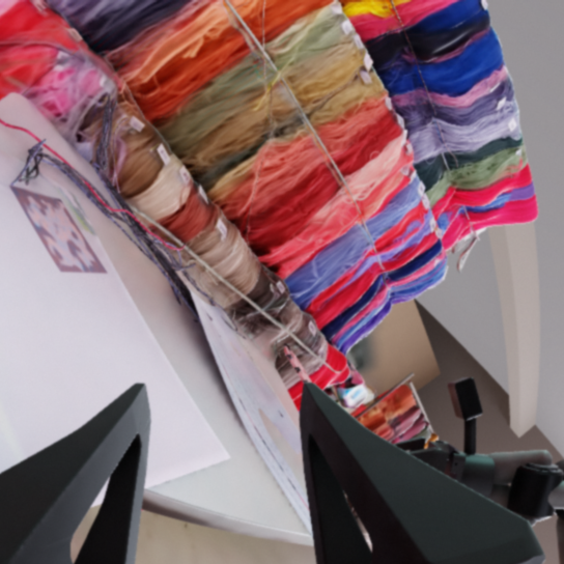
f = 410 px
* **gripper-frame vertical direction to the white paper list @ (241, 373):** down
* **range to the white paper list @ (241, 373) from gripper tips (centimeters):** 35.5
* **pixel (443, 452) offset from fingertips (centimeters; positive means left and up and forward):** [-20.0, -21.1, 13.9]
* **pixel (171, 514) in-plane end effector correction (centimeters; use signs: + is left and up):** [3.3, -11.5]
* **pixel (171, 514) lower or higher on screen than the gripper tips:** lower
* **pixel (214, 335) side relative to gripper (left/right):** left
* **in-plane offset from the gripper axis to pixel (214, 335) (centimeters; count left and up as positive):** [2.0, -16.4]
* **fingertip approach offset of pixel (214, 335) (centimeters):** 28.6
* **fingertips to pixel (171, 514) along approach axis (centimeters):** 3.3
